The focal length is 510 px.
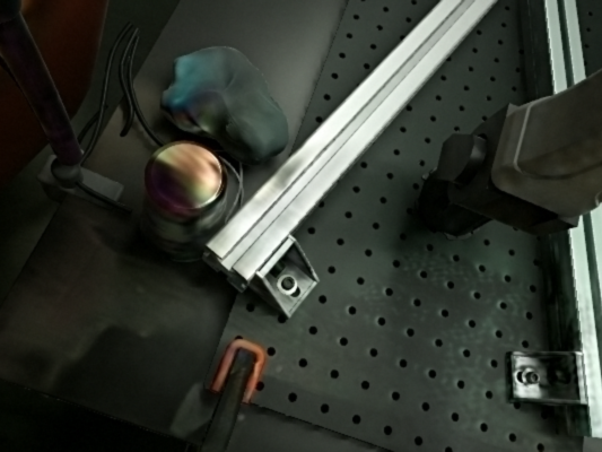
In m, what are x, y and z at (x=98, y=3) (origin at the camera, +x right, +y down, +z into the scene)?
(-0.239, -0.263, 0.612)

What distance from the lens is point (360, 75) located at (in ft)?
1.571

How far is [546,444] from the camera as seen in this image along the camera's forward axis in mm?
402

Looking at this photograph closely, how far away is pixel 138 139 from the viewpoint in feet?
1.382

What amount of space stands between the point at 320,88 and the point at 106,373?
11.52 inches

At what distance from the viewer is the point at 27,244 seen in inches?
43.36

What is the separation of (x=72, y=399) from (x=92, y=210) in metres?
0.136

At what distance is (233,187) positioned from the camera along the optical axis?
427 millimetres

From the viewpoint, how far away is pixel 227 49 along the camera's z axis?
1.393 feet

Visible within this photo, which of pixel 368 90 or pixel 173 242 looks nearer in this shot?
pixel 173 242

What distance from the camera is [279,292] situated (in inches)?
15.29

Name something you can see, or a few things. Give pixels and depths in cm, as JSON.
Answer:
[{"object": "shiny metal cylinder", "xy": [184, 220], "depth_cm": 32.6}]

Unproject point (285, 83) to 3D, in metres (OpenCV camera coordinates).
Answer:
(-0.014, -0.132, 0.472)

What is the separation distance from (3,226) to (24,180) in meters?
0.111

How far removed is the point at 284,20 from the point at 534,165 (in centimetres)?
30.6

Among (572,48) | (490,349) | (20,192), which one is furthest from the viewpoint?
(20,192)

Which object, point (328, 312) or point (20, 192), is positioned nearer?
point (328, 312)

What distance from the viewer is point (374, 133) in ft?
1.354
